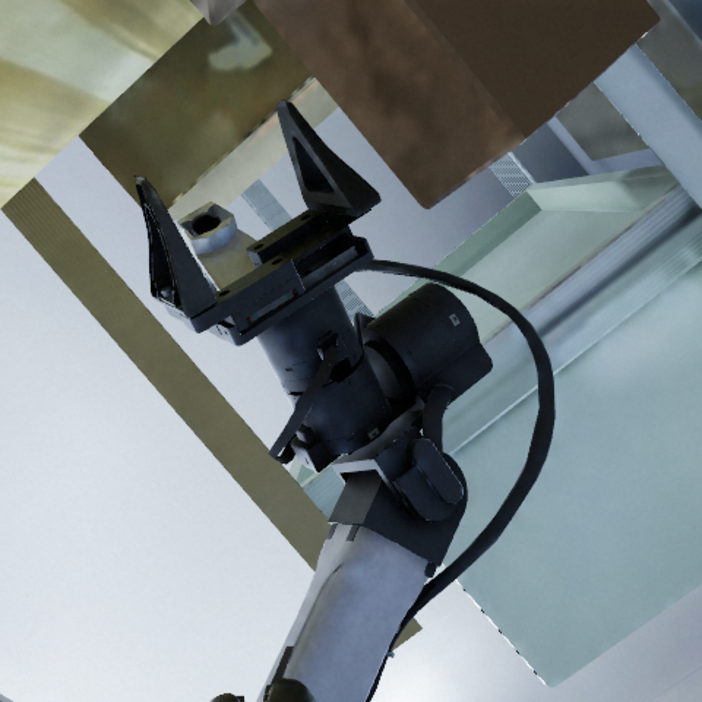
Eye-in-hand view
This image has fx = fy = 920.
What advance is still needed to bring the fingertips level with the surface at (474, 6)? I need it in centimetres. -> Close to 35.6 cm.
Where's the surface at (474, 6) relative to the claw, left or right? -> Going by the photo, right.
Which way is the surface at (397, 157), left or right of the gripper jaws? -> Right, I think.
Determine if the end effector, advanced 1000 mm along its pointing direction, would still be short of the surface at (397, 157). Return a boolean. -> False
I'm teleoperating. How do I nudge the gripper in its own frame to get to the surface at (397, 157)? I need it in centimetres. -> Move the gripper 7.6 cm right, 8.1 cm down and 40.5 cm forward.
